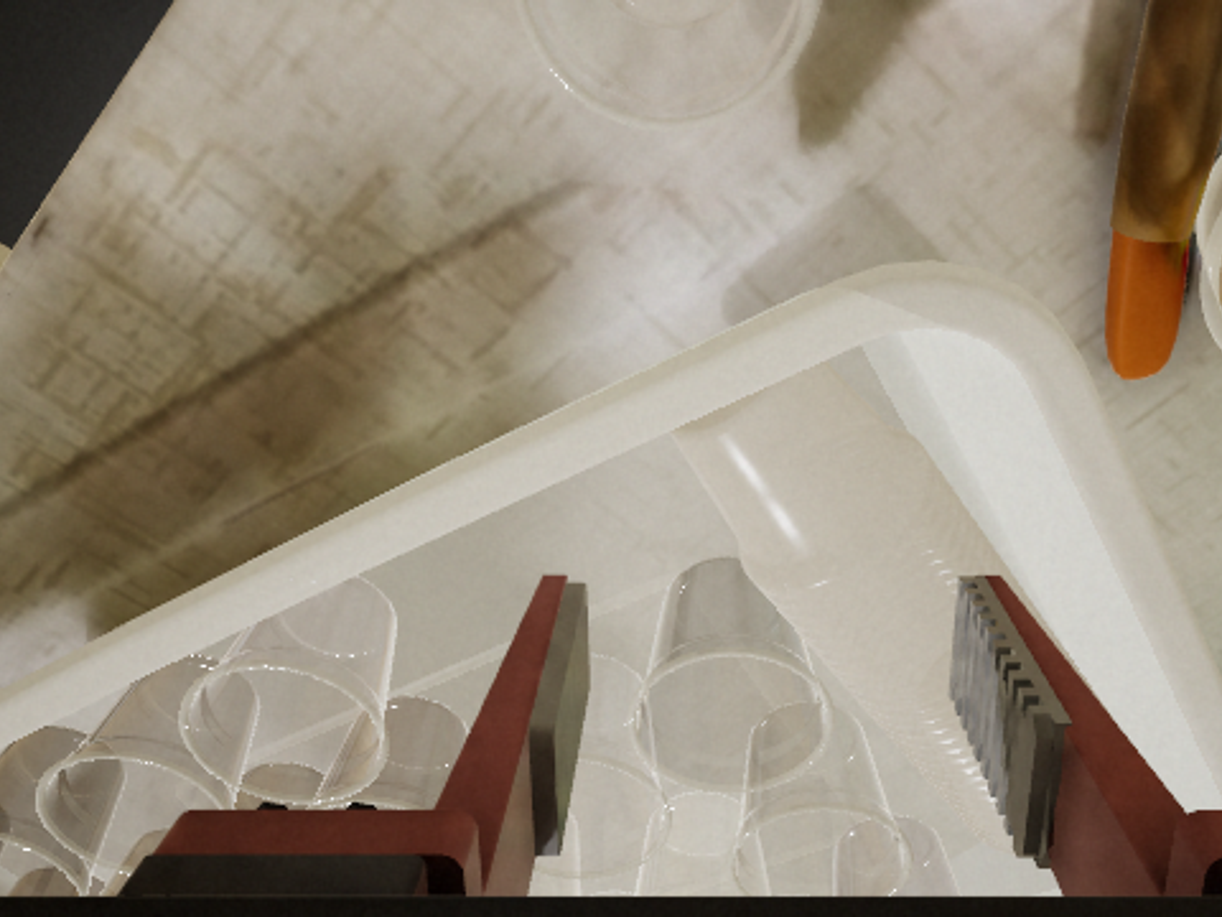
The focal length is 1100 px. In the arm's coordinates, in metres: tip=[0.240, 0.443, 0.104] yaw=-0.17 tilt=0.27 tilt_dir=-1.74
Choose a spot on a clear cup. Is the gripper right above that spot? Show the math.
Clear cup: pixel (253, 709)
Going straight down, the gripper lands at: (758, 479)
Offset right in the picture ≈ -0.116 m
Offset up in the picture ≈ -0.078 m
Picture right, in the arm's axes = (cos(yaw), sin(yaw)) = (cos(-0.17), sin(-0.17)) = (0.986, -0.169)
Picture up, in the arm's axes = (-sin(yaw), cos(yaw)) = (0.169, 0.986)
Move = offset right × picture right + offset up × picture up = -0.116 × (0.986, -0.169) + (-0.078) × (0.169, 0.986) = (-0.128, -0.057) m
Goal = tip + move = (0.240, 0.443) + (-0.128, -0.057) = (0.112, 0.386) m
Length of the move = √((-0.128)² + (-0.057)²) = 0.140 m
Lined up (within 0.02 m)? 0.140 ≥ 0.02, so no
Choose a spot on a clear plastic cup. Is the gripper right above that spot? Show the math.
Clear plastic cup: pixel (759, 683)
Going straight down, the gripper lands at: (758, 479)
Offset right in the picture ≈ 0.004 m
Offset up in the picture ≈ -0.078 m
Picture right, in the arm's axes = (cos(yaw), sin(yaw)) = (cos(-0.17), sin(-0.17)) = (0.986, -0.169)
Picture up, in the arm's axes = (-sin(yaw), cos(yaw)) = (0.169, 0.986)
Move = offset right × picture right + offset up × picture up = 0.004 × (0.986, -0.169) + (-0.078) × (0.169, 0.986) = (-0.009, -0.078) m
Goal = tip + move = (0.240, 0.443) + (-0.009, -0.078) = (0.231, 0.365) m
Length of the move = √((-0.009)² + (-0.078)²) = 0.079 m
Lined up (within 0.02 m)? 0.079 ≥ 0.02, so no
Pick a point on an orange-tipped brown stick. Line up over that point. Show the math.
Orange-tipped brown stick: pixel (1151, 164)
Going straight down, the gripper lands at: (758, 479)
Offset right in the picture ≈ 0.070 m
Offset up in the picture ≈ 0.049 m
Picture right, in the arm's axes = (cos(yaw), sin(yaw)) = (cos(-0.17), sin(-0.17)) = (0.986, -0.169)
Picture up, in the arm's axes = (-sin(yaw), cos(yaw)) = (0.169, 0.986)
Move = offset right × picture right + offset up × picture up = 0.070 × (0.986, -0.169) + 0.049 × (0.169, 0.986) = (0.077, 0.036) m
Goal = tip + move = (0.240, 0.443) + (0.077, 0.036) = (0.317, 0.479) m
Length of the move = √(0.077² + 0.036²) = 0.085 m
Lined up before moving (within 0.02 m)? 0.085 ≥ 0.02, so no
